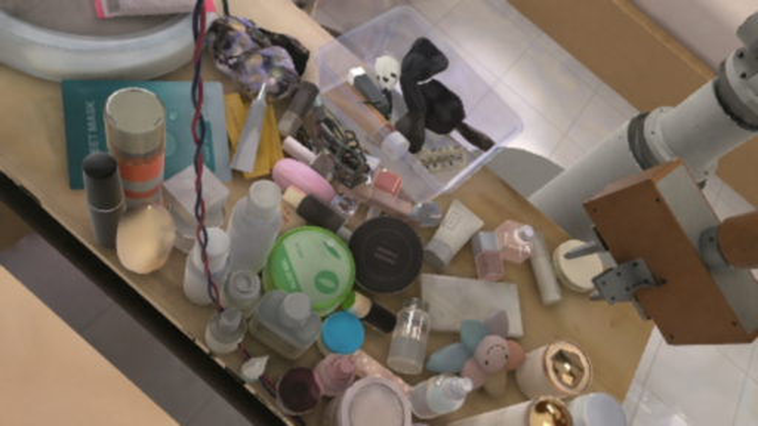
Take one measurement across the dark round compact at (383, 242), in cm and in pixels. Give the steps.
Real span: about 9.3 cm
Endpoints: (378, 216), (395, 292)
Apparent span = sqrt((395 - 378)^2 + (292 - 216)^2) = 78 px
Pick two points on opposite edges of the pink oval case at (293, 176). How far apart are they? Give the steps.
Real span: about 7.3 cm
Endpoints: (272, 171), (331, 186)
Apparent span = sqrt((331 - 272)^2 + (186 - 171)^2) = 61 px
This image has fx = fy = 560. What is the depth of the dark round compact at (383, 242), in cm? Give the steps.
Distance = focal length * real span / apparent span = 560 * 9.3 / 78 = 66.8 cm
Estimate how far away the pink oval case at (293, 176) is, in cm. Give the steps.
Distance = focal length * real span / apparent span = 560 * 7.3 / 61 = 67.0 cm
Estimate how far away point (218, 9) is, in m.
0.79
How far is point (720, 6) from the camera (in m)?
1.82
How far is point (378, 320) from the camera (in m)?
0.63
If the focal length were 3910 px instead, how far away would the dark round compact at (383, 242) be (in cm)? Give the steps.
Distance = focal length * real span / apparent span = 3910 * 9.3 / 78 = 466.2 cm
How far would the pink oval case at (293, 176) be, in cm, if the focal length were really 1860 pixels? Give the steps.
Distance = focal length * real span / apparent span = 1860 * 7.3 / 61 = 222.6 cm
